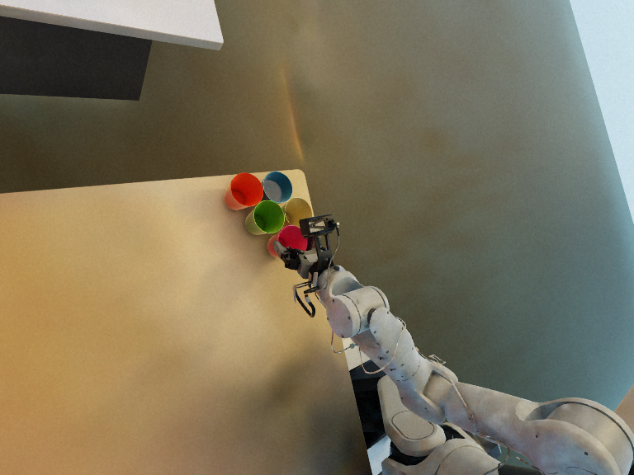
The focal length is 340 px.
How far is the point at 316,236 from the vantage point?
661 mm

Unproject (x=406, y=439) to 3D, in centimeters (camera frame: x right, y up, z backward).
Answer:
(24.1, -54.3, -91.7)

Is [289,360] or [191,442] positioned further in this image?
[289,360]

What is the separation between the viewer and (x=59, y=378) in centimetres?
59.8

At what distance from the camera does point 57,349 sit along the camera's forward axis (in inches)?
23.76

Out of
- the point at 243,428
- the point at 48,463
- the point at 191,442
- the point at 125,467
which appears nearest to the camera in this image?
the point at 48,463

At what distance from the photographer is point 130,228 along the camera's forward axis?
0.698m

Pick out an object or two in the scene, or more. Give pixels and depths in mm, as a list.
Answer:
- blue plastic cup (272, 185): 847 mm
- green plastic cup (263, 223): 861 mm
- orange red plastic cup (241, 185): 817 mm

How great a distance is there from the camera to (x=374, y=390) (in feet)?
4.281

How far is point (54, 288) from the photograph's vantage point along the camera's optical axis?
616 mm

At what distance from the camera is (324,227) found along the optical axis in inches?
26.16

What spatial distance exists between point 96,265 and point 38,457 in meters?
0.326

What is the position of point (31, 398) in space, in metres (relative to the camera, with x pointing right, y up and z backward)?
(-0.481, -0.272, -0.575)

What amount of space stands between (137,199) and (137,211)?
0.027 m

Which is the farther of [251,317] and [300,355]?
[300,355]

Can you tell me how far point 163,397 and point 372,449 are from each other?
1.012 metres

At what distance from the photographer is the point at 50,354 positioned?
0.598m

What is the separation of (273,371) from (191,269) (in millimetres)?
310
